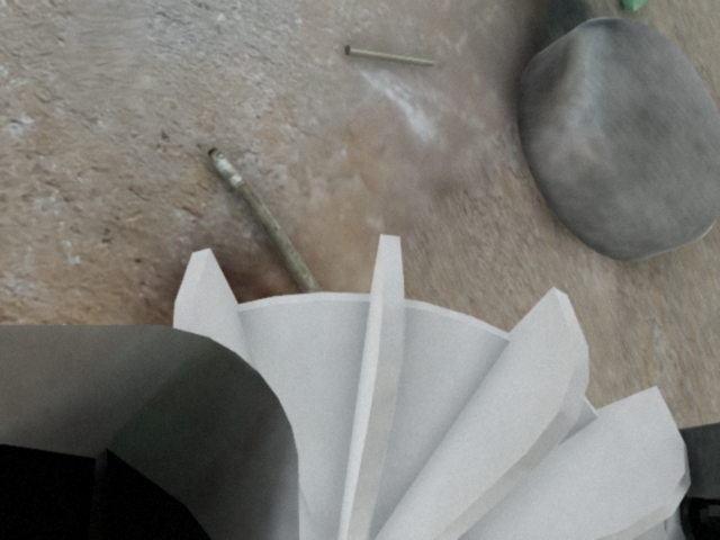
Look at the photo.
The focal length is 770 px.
> Distance of the long thin rod at (304, 282) from the lens? (in mm)
Roughly 250 mm.
> Depth estimate for the spot at pixel (333, 488), please. (in mm)
It's about 105 mm away.
> Pick the nearer of the spot at pixel (700, 208) and the spot at pixel (699, 504).
Pretty sure it's the spot at pixel (699, 504).
> Work out whether the spot at pixel (572, 351) or the spot at pixel (552, 105) is the more distant one.
I think the spot at pixel (552, 105).
> What is the distance between the camera and the small pin at (428, 62)? (in mm)
Approximately 315 mm.
> If I drew a straight line from the long thin rod at (304, 282) to the spot at pixel (572, 351), how long would it be? (in mm)
About 167 mm.
> quick check: the spot at pixel (619, 129) or the spot at pixel (197, 254) closer to cam?
Going with the spot at pixel (197, 254).
> need distance the spot at pixel (333, 488) to the small pin at (428, 62)
(in mm)
It comes to 242 mm.
